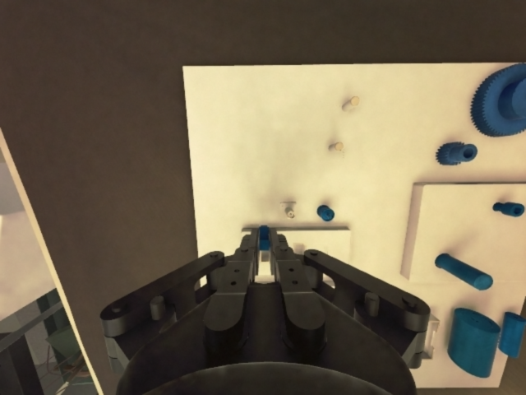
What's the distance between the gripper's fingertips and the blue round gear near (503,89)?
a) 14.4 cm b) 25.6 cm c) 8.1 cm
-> b
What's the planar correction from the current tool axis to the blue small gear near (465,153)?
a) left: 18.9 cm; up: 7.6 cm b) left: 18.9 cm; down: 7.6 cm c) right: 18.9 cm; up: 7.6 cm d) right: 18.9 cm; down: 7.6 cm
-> c
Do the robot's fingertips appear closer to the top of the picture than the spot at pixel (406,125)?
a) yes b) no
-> b
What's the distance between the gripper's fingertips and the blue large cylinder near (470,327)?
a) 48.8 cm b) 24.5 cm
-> b
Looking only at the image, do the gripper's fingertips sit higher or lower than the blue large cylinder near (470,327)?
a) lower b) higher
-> b
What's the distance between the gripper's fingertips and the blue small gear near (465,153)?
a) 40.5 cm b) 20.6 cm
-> b
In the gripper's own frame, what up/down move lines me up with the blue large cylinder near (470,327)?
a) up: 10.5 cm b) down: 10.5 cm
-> b
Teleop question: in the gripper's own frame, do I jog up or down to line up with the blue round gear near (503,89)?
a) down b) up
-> b
